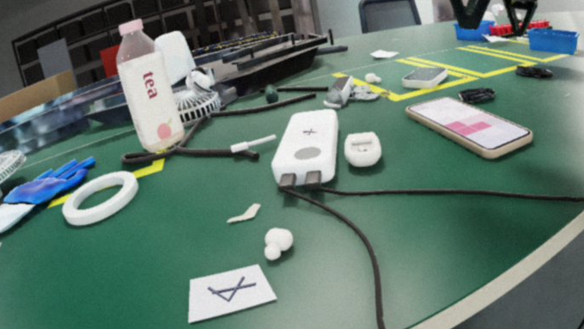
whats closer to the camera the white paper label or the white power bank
The white paper label
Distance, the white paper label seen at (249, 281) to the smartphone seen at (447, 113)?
0.316 m
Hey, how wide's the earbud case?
0.037 m
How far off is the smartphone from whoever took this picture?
0.400 m
